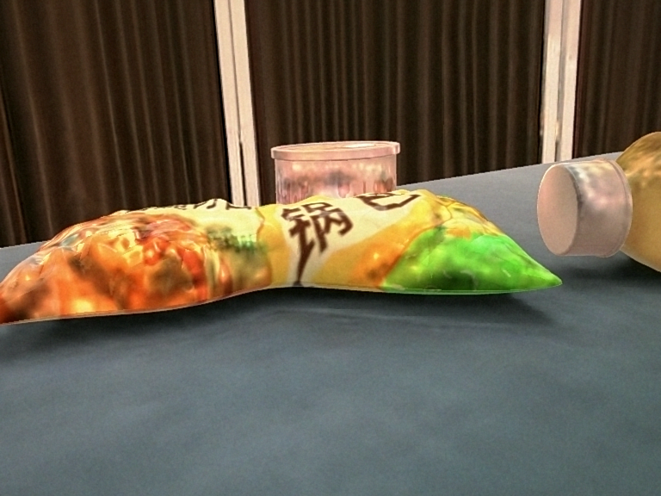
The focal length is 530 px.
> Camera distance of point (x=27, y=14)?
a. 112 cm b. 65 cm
b
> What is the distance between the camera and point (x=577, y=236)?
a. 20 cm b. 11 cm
a
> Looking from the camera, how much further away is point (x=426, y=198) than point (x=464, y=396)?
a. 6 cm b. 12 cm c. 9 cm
a
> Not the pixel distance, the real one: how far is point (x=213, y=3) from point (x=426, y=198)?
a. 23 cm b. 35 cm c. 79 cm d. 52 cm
c
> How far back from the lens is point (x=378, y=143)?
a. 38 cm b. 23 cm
a
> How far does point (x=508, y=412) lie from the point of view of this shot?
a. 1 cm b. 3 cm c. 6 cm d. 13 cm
d
